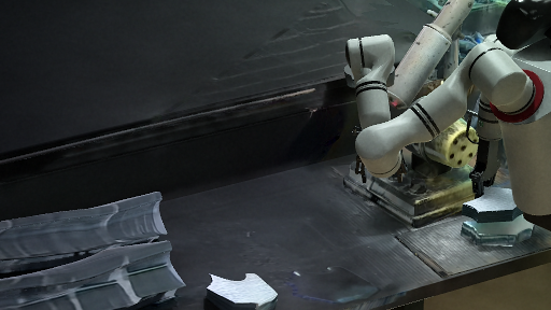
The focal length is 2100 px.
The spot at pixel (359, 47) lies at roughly 13ft from the camera.
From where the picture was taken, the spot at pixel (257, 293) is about 13ft away.
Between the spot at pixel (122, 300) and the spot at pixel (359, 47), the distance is 2ft.
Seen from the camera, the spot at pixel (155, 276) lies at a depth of 13ft.
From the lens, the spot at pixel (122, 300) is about 13ft away.
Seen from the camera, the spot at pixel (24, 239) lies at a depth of 14ft.
